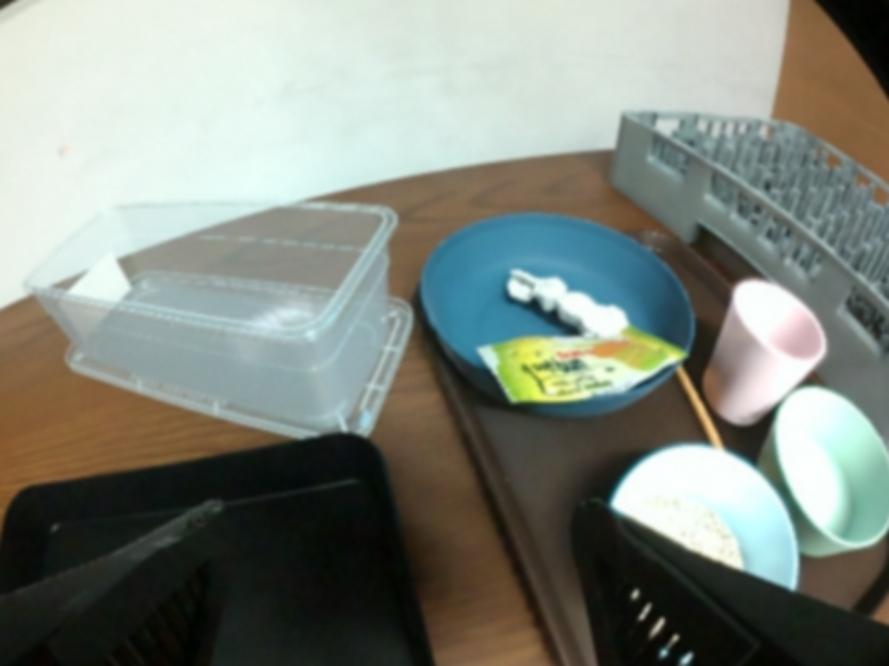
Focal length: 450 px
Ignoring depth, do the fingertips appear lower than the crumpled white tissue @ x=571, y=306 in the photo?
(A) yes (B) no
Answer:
A
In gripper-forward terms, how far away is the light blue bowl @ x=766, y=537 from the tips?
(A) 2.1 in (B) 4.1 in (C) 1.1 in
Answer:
A
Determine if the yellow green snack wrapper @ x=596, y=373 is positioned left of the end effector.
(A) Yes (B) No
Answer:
B
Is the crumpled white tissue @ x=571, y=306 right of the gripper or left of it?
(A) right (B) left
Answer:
A
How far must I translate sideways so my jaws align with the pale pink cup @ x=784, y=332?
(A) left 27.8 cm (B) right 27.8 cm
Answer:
B
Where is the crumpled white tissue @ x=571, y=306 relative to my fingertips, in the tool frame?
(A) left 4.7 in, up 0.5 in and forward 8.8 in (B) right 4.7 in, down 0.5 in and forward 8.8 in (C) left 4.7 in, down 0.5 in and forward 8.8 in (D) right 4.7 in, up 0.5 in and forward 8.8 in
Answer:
B
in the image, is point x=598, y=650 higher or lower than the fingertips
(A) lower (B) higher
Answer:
A
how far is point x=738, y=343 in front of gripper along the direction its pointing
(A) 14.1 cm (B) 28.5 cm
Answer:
A
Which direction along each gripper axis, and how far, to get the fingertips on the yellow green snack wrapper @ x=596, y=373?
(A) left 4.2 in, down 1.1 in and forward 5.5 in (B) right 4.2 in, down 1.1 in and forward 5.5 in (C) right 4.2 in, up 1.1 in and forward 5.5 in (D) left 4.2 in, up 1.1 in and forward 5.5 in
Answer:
B
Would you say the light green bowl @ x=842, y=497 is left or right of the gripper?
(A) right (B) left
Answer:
A
